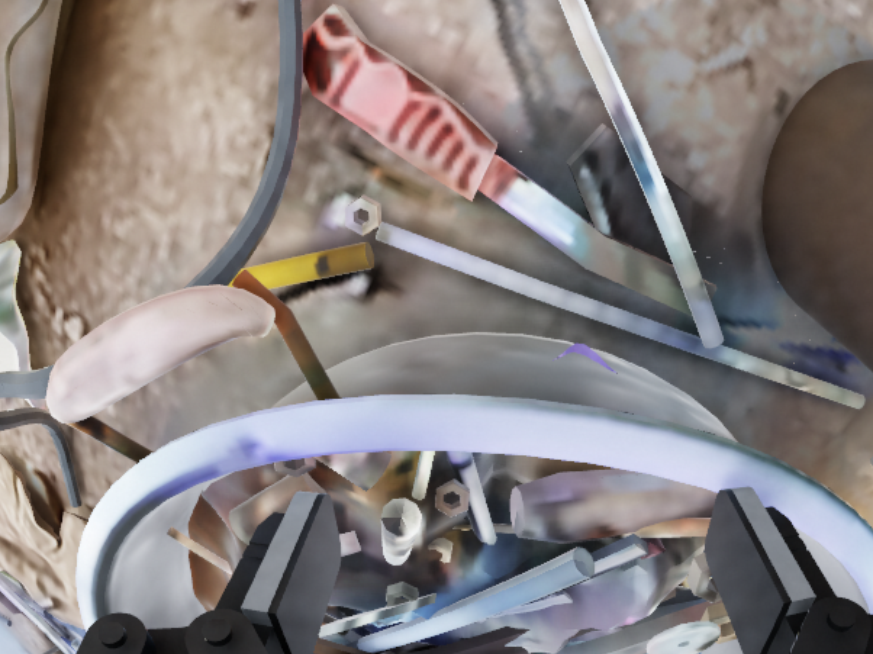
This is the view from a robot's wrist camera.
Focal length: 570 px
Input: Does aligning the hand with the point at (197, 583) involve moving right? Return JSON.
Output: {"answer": false}
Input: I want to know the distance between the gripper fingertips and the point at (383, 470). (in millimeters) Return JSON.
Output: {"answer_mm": 48}
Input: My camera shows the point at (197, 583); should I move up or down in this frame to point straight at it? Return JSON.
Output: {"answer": "down"}
